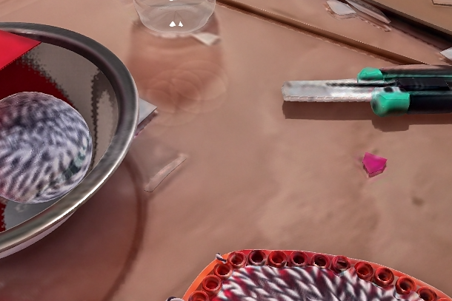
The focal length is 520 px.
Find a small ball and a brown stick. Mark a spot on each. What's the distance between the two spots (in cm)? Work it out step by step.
Small ball: at (31, 157), depth ~ 22.7 cm
Brown stick: at (240, 5), depth ~ 40.4 cm
Gap in the image plane ~ 15.8 cm
Depth gap = 40.4 - 22.7 = 17.7 cm
Distance = sqrt(gap in the image plane**2 + depth gap**2) = sqrt(15.8**2 + 17.7**2) = 23.7 cm
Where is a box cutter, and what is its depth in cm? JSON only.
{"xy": [381, 90], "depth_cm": 30.8}
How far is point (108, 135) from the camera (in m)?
0.272
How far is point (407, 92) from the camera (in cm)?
30.8
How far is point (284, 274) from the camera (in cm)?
22.0
